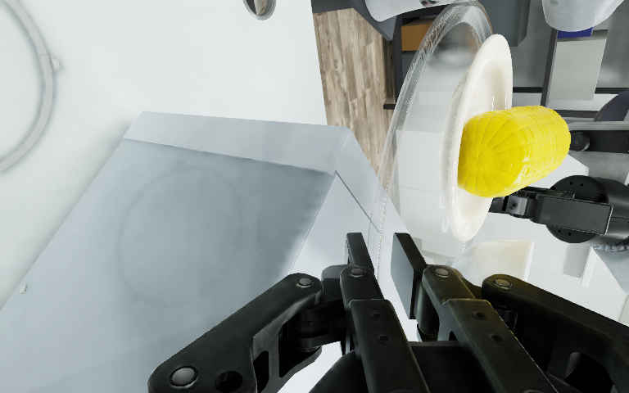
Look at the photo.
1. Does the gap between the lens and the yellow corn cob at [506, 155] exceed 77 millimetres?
yep
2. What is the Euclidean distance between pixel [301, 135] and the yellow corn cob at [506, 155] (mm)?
120 millimetres
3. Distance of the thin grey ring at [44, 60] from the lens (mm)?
296 millimetres
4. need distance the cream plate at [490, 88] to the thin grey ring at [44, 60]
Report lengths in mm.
355 millimetres
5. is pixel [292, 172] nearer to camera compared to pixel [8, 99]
yep
